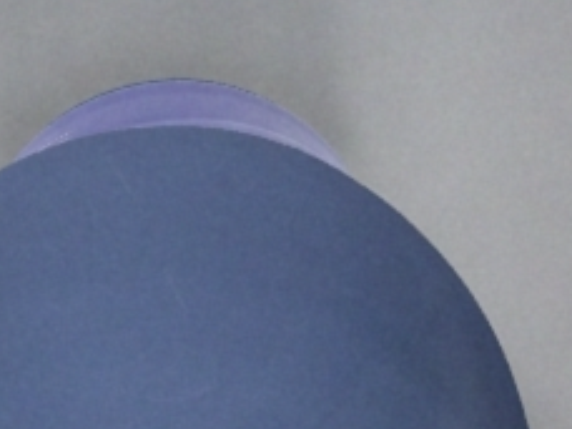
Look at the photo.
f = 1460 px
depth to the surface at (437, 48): 29.4 centimeters
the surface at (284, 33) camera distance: 29.1 centimeters
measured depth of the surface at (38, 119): 28.9 centimeters
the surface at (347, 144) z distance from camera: 29.5 centimeters
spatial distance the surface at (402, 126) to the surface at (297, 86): 2.3 centimeters
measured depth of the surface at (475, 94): 29.6 centimeters
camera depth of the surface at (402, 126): 29.5 centimeters
